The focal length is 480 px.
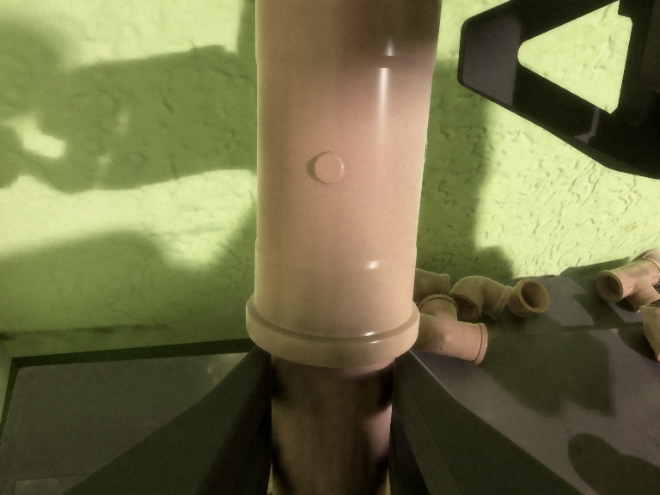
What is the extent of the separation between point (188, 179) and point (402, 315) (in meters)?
0.29

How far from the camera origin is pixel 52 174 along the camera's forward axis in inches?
12.66

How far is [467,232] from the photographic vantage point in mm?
457

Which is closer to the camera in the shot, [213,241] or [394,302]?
[394,302]

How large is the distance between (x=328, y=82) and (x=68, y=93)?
0.887ft

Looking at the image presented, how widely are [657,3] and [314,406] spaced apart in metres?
0.08

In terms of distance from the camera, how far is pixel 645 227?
512 mm

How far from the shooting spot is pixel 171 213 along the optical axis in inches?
14.44

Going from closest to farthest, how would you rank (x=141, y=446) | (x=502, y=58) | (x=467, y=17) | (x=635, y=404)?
(x=141, y=446) < (x=502, y=58) < (x=467, y=17) < (x=635, y=404)

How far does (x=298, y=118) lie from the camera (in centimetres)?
7.5

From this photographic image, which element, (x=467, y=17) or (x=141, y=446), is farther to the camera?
(x=467, y=17)

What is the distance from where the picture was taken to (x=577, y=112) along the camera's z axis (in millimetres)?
128

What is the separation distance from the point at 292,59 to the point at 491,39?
64 mm

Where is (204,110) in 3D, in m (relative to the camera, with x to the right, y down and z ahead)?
(-0.081, -0.088, 0.310)

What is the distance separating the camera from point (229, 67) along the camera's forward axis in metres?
0.29

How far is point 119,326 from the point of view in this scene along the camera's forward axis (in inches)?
17.83

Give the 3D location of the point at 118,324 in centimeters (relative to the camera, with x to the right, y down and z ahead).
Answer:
(-19.7, 7.2, 45.0)

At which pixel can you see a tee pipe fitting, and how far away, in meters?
(447, 335), 0.399 meters
